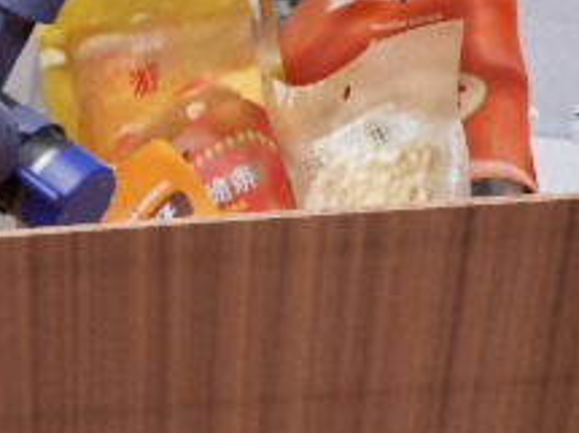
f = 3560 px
| nearest to cam (the spot at (x=176, y=127)|the spot at (x=534, y=103)) | spot at (x=176, y=127) |
| closer: the spot at (x=397, y=165) or the spot at (x=556, y=154) | spot at (x=397, y=165) |
| depth to the spot at (x=494, y=55) (cm) | 277 |
| the spot at (x=235, y=189) depth from viewpoint (cm) | 274 |
| the spot at (x=4, y=60) distance to camera (cm) | 242 |
